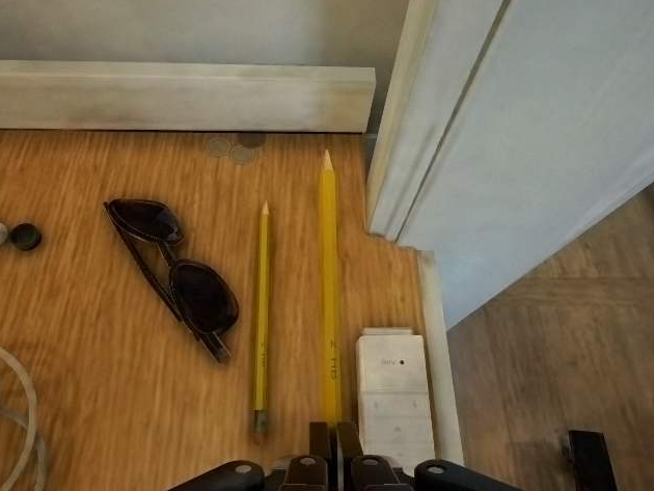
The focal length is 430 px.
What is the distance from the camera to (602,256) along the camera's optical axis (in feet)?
3.88

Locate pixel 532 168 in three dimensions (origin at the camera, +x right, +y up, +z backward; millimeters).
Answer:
(114, 43, -242)

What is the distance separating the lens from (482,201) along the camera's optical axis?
0.27 m

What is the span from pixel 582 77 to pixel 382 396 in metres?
0.20

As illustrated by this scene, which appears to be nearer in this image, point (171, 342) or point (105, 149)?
point (171, 342)

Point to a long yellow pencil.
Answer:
(262, 385)

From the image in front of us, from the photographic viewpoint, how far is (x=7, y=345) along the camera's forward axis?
0.28 metres

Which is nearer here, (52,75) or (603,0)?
(603,0)

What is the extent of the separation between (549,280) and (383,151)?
1037mm

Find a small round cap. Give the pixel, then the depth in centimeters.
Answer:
(27,240), 30.8 centimeters

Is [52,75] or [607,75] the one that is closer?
[607,75]

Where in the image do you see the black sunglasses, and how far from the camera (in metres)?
(200, 312), 0.287 metres

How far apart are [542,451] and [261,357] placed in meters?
0.94

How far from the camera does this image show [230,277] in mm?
311

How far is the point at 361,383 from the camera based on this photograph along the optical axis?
0.27 m

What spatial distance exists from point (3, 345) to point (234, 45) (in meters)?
0.26

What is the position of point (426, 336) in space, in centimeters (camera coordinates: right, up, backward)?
(6.9, -6.4, -30.3)

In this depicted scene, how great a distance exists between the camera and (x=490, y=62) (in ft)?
0.57

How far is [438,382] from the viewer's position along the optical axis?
11.78 inches

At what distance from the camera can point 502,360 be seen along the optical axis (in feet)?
3.44
